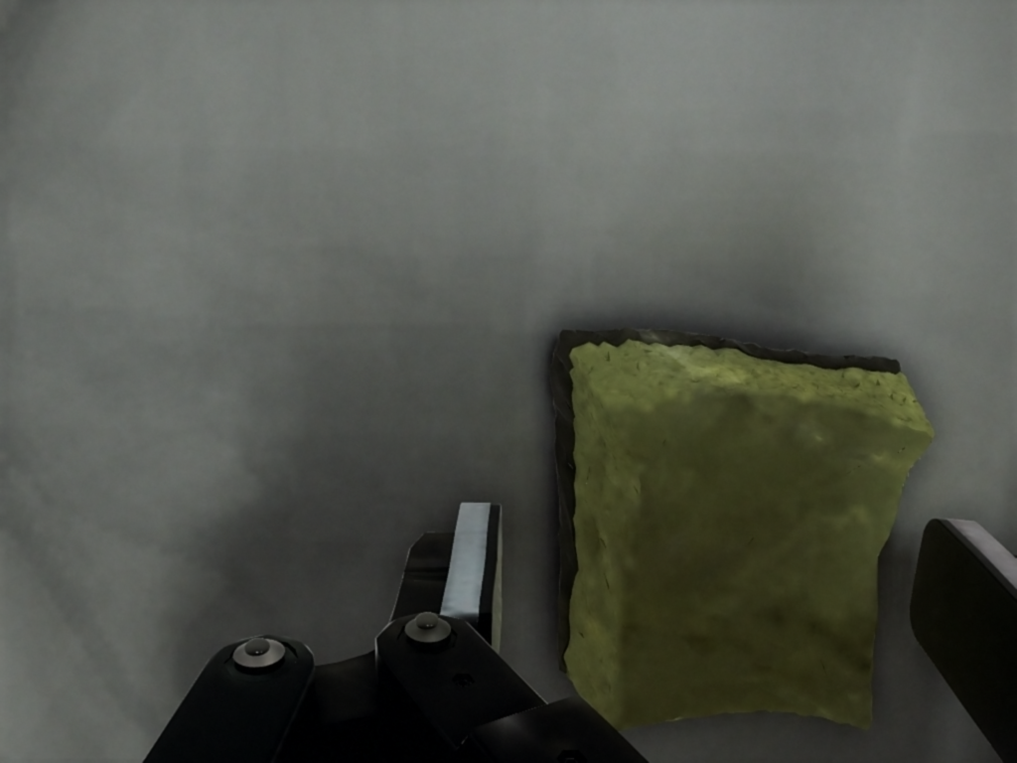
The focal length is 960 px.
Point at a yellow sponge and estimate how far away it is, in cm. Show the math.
Position in the image: (735, 469)
Edge pixels: (741, 342), (743, 712)
Span in the image = sqrt((743 - 741)**2 + (712 - 342)**2) = 370 px
Physical span ~ 6.3 cm
Distance = focal length * physical span / span in the image = 960 * 6.3 / 370 = 16.3 cm
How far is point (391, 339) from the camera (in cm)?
16.5
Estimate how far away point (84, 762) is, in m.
0.192
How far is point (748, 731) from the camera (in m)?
0.188
